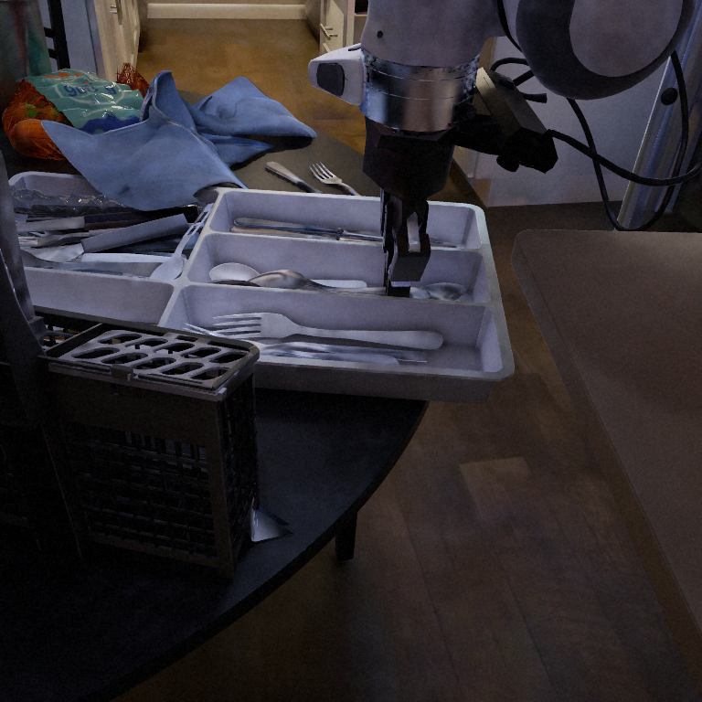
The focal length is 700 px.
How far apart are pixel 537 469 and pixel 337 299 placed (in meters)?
1.035

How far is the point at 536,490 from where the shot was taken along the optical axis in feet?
4.801

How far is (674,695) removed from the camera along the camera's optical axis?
3.736ft

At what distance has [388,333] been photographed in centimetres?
60.8

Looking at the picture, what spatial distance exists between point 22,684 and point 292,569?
16.3 cm

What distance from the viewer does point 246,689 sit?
110.9 cm

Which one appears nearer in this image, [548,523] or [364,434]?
[364,434]

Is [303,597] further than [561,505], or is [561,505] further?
[561,505]

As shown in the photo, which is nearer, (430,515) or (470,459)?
(430,515)

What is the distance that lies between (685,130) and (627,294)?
0.648 feet

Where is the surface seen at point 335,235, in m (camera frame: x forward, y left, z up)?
(0.771, 0.017, 0.127)

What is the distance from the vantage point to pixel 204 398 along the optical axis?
1.123 ft

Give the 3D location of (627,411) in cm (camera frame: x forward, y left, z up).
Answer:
(35.4, -13.9, -3.1)

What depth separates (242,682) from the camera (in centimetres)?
111.8

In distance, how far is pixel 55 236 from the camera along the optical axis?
689 millimetres

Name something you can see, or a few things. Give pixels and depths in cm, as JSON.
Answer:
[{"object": "grey dishwasher cutlery basket", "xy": [82, 449], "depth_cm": 42.4}, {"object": "metal cutlery", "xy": [393, 353], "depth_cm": 60.7}, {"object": "light blue towel", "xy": [195, 152], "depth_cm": 78.2}]

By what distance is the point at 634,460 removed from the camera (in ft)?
1.074

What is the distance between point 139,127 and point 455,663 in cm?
94.4
